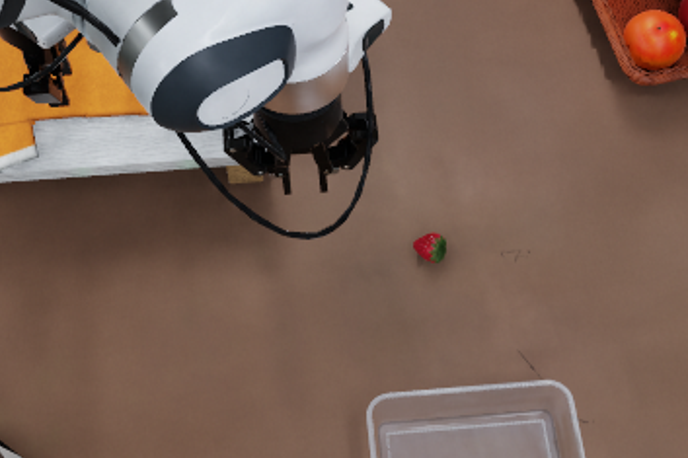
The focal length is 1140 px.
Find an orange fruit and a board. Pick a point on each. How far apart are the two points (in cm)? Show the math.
Orange fruit: pixel (657, 49), depth ≈ 135.6 cm
Board: pixel (92, 143), depth ≈ 127.9 cm
Gap across the image ≈ 66.7 cm
Depth gap = 135.6 - 127.9 = 7.7 cm
Total distance = √(gap across the image² + depth gap²) = √(66.7² + 7.7²) = 67.1 cm
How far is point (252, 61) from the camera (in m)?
0.77
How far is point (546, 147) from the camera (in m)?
1.36
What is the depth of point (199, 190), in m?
1.35
